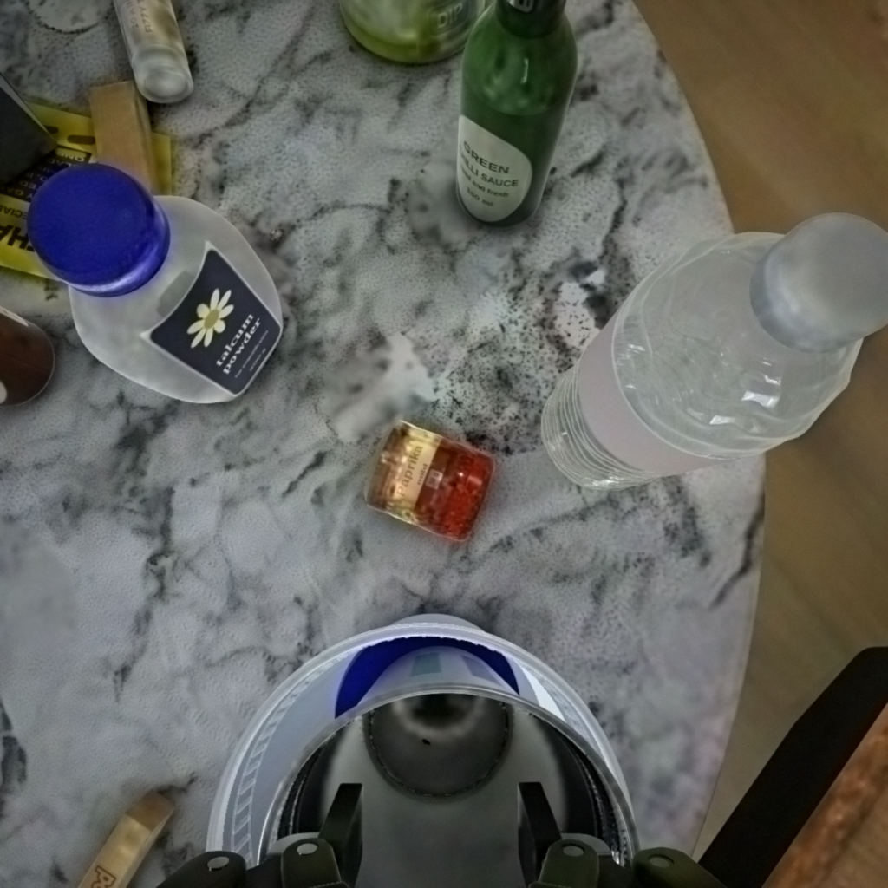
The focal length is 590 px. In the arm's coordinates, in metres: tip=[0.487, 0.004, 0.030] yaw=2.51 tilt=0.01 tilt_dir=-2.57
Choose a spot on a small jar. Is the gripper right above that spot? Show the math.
Small jar: at (431, 467)
Going straight down, the gripper lands at: (441, 724)
Offset right in the picture ≈ -0.004 m
Offset up in the picture ≈ 0.114 m
Picture right, in the arm's axes = (cos(yaw), sin(yaw)) = (cos(2.51), sin(2.51)) = (-0.807, 0.590)
Picture up, in the arm's axes = (-sin(yaw), cos(yaw)) = (-0.590, -0.807)
Move = offset right × picture right + offset up × picture up = -0.004 × (-0.807, 0.590) + 0.114 × (-0.590, -0.807) = (-0.064, -0.094) m
Target = tip + move = (0.487, 0.004) + (-0.064, -0.094) = (0.423, -0.090) m
Distance to move = √((-0.064)² + (-0.094)²) = 0.114 m
Lined up (within 0.02 m)? 0.114 ≥ 0.02, so no
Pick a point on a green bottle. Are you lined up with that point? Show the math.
Green bottle: at (524, 110)
Going straight down, the gripper lands at: (441, 724)
Offset right in the picture ≈ 0.034 m
Offset up in the picture ≈ 0.254 m
Picture right, in the arm's axes = (cos(yaw), sin(yaw)) = (cos(2.51), sin(2.51)) = (-0.807, 0.590)
Picture up, in the arm's axes = (-sin(yaw), cos(yaw)) = (-0.590, -0.807)
Move = offset right × picture right + offset up × picture up = 0.034 × (-0.807, 0.590) + 0.254 × (-0.590, -0.807) = (-0.177, -0.185) m
Target = tip + move = (0.487, 0.004) + (-0.177, -0.185) = (0.310, -0.181) m
Distance to move = √((-0.177)² + (-0.185)²) = 0.256 m
Lined up (within 0.02 m)? 0.256 ≥ 0.02, so no
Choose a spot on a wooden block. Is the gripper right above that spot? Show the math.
Wooden block: at (124, 840)
Going straight down, the gripper lands at: (441, 724)
Offset right in the picture ≈ -0.139 m
Offset up in the picture ≈ -0.049 m
Picture right, in the arm's axes = (cos(yaw), sin(yaw)) = (cos(2.51), sin(2.51)) = (-0.807, 0.590)
Picture up, in the arm's axes = (-sin(yaw), cos(yaw)) = (-0.590, -0.807)
Move = offset right × picture right + offset up × picture up = -0.139 × (-0.807, 0.590) + (-0.049) × (-0.590, -0.807) = (0.141, -0.042) m
Target = tip + move = (0.487, 0.004) + (0.141, -0.042) = (0.628, -0.038) m
Distance to move = √(0.141² + (-0.042)²) = 0.147 m
Lined up (within 0.02 m)? 0.147 ≥ 0.02, so no
